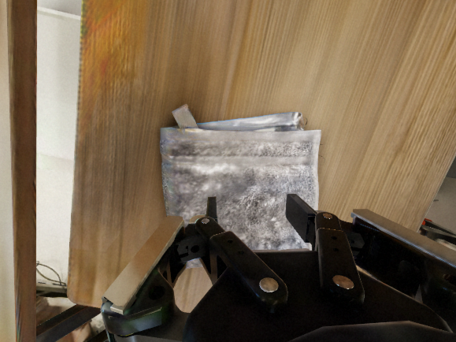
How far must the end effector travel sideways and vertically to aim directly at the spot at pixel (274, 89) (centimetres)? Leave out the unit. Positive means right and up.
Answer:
[3.8, 10.1]
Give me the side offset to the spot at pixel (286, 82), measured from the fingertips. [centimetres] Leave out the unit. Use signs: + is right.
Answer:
5.0
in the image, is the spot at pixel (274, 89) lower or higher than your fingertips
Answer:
higher
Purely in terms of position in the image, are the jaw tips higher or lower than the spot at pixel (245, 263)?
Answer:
higher
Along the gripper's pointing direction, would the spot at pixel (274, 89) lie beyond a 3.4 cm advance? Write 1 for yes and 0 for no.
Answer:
1
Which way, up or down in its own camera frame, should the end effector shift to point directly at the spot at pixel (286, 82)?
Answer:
up
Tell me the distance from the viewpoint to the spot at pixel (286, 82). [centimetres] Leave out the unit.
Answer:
21.8
